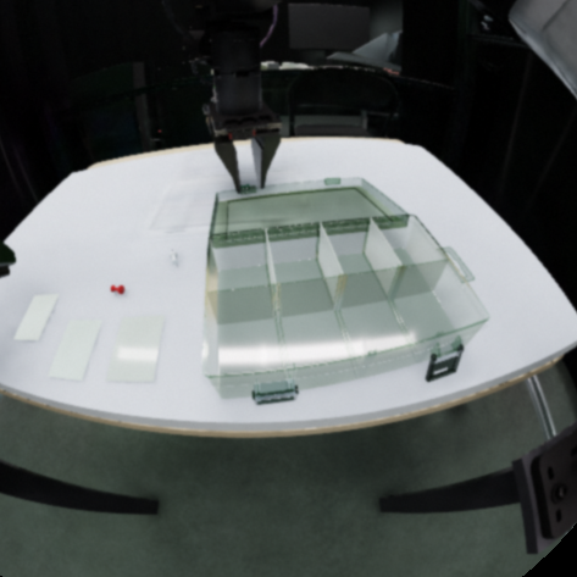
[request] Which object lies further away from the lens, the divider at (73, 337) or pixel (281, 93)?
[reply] Pixel (281, 93)
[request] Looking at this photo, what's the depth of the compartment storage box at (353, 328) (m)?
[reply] 0.213 m
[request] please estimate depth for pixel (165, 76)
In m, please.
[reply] 1.437 m
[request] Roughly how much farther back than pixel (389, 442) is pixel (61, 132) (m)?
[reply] 0.240 m
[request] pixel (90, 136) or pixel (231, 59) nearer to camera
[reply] Pixel (231, 59)
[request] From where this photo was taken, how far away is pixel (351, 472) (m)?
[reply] 0.645 m
